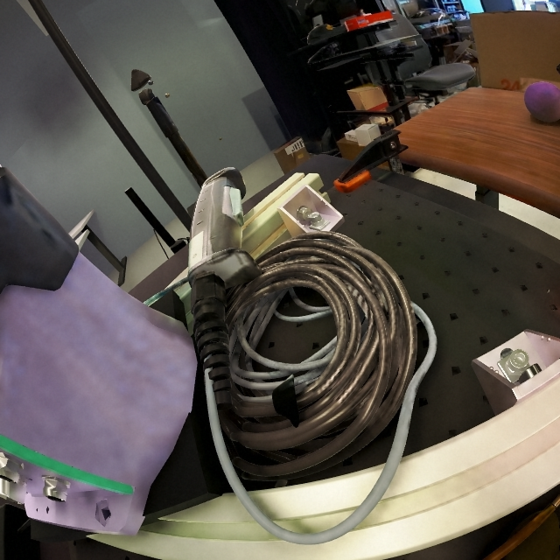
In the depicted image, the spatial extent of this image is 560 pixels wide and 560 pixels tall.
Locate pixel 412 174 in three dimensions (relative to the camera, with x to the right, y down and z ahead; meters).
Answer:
(0.857, -0.681, 1.628)

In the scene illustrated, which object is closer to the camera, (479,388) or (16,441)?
(16,441)

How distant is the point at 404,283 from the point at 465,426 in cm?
10.6

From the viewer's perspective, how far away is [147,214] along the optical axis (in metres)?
0.409

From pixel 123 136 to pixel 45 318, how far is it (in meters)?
0.443

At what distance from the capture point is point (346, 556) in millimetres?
67

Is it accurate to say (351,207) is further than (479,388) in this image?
Yes

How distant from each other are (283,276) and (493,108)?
45.2 centimetres

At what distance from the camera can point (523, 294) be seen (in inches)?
5.31

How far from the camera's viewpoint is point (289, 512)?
8.8cm

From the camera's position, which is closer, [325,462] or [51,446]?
[51,446]

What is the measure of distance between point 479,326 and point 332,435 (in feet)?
0.349

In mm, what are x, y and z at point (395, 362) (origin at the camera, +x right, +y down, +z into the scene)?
(62, 45, 142)

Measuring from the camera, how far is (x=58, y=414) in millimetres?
84

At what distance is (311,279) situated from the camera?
7.26 inches

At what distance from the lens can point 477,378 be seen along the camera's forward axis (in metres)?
0.122

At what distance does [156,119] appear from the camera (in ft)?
1.117
